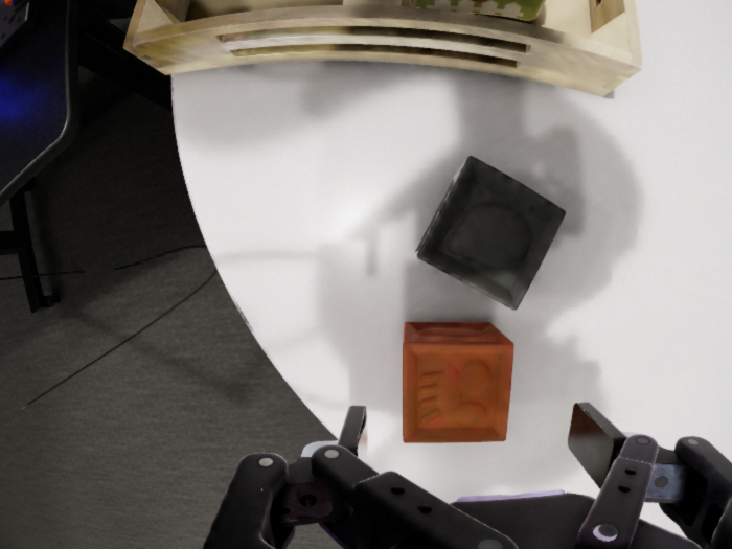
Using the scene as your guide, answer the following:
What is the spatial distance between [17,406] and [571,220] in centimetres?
193.2

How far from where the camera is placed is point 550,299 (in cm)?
22.7

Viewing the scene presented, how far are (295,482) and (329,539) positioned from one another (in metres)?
1.232

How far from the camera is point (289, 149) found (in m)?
0.236

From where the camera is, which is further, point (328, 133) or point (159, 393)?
point (159, 393)

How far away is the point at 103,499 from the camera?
113.8 centimetres

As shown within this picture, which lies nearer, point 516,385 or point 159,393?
point 516,385

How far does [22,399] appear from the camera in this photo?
45.02 inches

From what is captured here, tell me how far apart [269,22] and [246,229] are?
12.5cm

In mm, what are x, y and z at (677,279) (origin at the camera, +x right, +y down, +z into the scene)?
(215, -3, 216)

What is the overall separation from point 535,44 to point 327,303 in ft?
0.627

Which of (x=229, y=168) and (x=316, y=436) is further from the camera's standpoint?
(x=316, y=436)

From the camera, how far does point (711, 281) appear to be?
21.2 centimetres

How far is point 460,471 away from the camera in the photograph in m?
0.240

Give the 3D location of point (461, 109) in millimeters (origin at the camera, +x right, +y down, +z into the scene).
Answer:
(56, -102, 224)

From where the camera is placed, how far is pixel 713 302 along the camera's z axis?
0.213 m

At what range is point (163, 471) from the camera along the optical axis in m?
1.090
